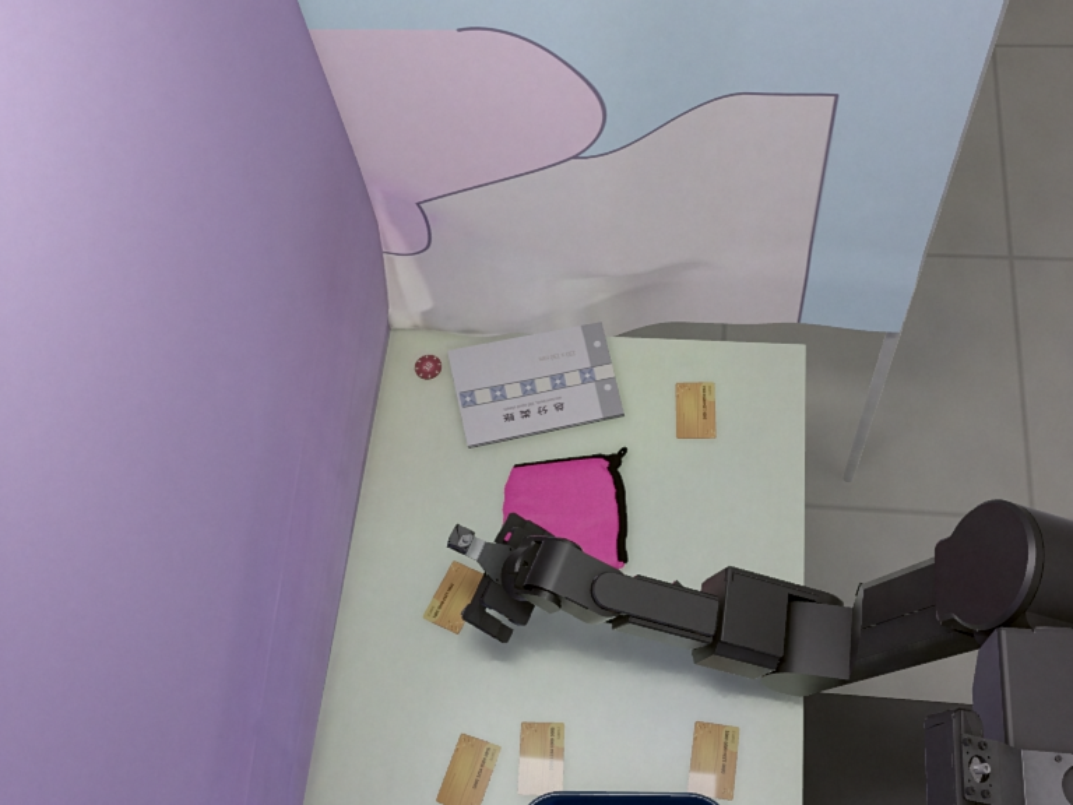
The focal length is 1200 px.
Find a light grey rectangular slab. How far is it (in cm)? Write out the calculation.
Pixel: (517, 368)
Edge pixels: (458, 399), (613, 367)
Span in the image = sqrt((613 - 458)^2 + (399 - 367)^2) = 158 px
Real span ≈ 22.3 cm
Depth = focal length * real span / span in the image = 1200 * 22.3 / 158 = 169.4 cm
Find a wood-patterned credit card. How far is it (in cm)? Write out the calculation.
Pixel: (706, 781)
Edge pixels: (690, 758), (736, 763)
Span in the image = sqrt((736 - 690)^2 + (763 - 758)^2) = 46 px
Real span ≈ 5.5 cm
Depth = focal length * real span / span in the image = 1200 * 5.5 / 46 = 143.5 cm
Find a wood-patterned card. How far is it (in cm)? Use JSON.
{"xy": [700, 408], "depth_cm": 165.5}
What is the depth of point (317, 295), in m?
1.273
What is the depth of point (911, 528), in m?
2.315
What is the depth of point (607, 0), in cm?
117.7
